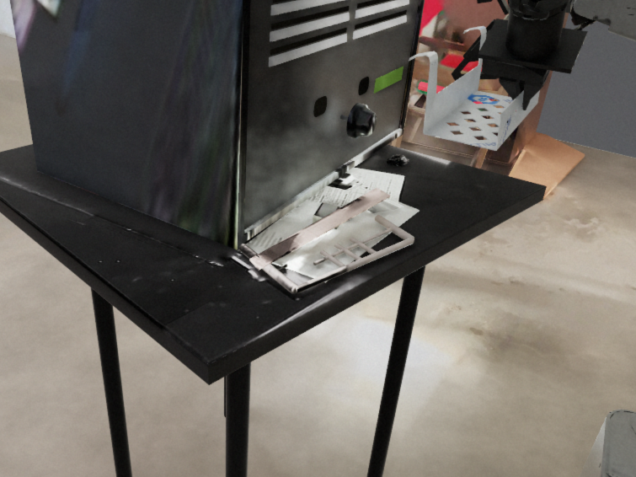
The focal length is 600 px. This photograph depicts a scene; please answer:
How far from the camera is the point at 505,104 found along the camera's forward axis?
2.815 ft

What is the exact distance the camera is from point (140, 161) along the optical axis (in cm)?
70.6

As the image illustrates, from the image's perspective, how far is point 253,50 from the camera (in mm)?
602

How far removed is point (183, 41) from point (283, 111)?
142 mm

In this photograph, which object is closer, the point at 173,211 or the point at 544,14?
the point at 544,14

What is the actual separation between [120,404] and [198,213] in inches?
22.61

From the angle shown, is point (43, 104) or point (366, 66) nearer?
point (43, 104)

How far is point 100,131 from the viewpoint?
72.0 cm

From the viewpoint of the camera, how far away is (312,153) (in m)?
0.79

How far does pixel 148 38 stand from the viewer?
2.046 feet

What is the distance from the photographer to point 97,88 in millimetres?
693

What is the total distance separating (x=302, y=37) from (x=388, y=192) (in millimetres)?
260

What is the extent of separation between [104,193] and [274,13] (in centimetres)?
32.8

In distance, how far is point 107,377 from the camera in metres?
1.05

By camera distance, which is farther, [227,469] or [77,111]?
[227,469]

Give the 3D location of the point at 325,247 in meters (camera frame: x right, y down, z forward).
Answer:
(0.009, 0.010, 0.701)

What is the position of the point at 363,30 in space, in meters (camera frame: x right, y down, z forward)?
(0.061, -0.278, 0.807)
